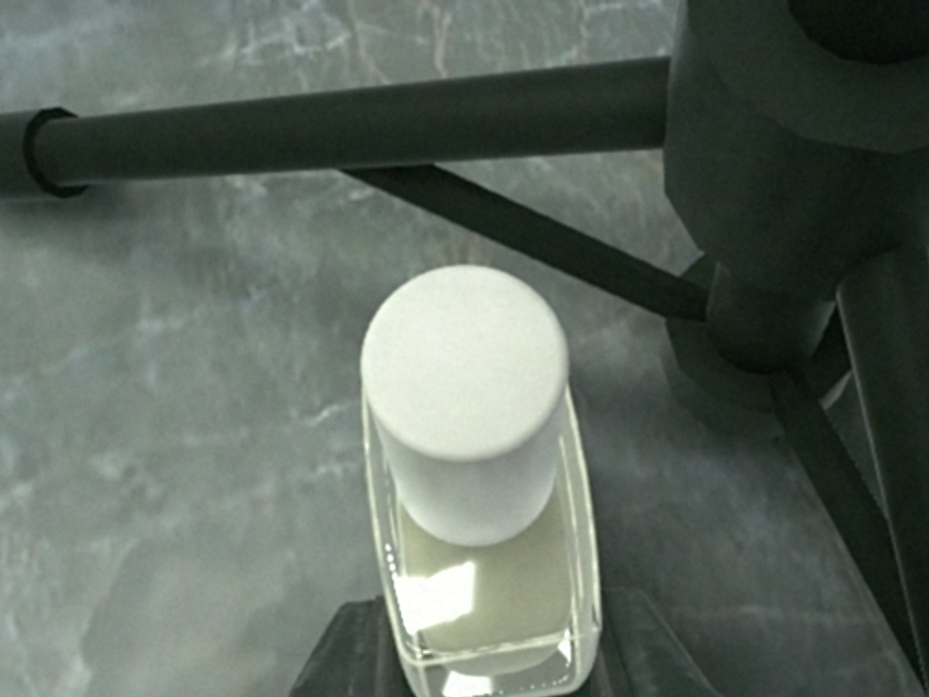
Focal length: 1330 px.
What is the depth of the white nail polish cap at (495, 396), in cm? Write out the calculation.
Physical span ≈ 1.5 cm
Edge pixels: (379, 435), (568, 372)
Span in pixels = √((568 − 379)² + (435 − 372)²) = 199 px
Depth = focal length × physical span ÷ span in pixels = 1330 × 1.5 ÷ 199 = 10.0 cm
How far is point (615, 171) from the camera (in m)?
0.18
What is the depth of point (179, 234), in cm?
17.6
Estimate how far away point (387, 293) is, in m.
0.17
